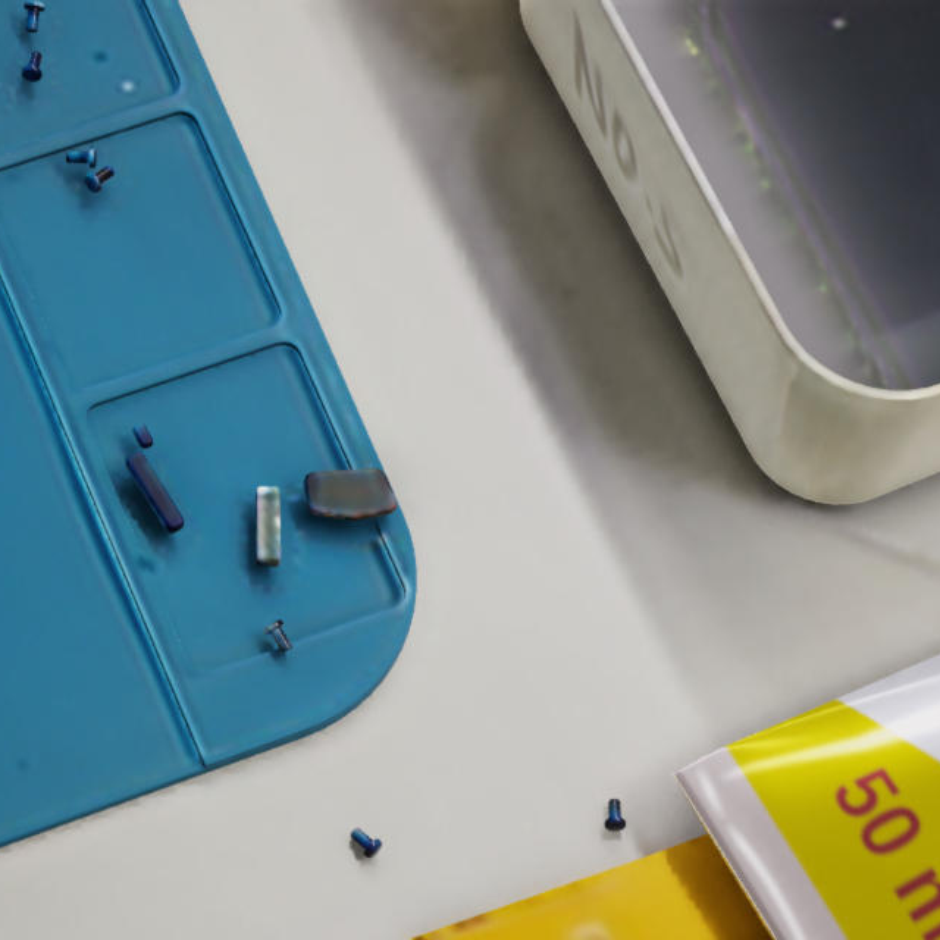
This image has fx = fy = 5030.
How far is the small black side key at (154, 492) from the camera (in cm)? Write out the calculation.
Physical size ≈ 1.1 cm
Opposite edges: (130, 453), (178, 529)
Size in pixels = sqrt((178 - 130)^2 + (529 - 453)^2) = 90 px
Distance = focal length * physical size / size in pixels = 5030 * 1.1 / 90 = 61.5 cm
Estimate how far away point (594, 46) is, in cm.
57.9
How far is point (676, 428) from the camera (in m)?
0.592
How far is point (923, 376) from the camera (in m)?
0.591
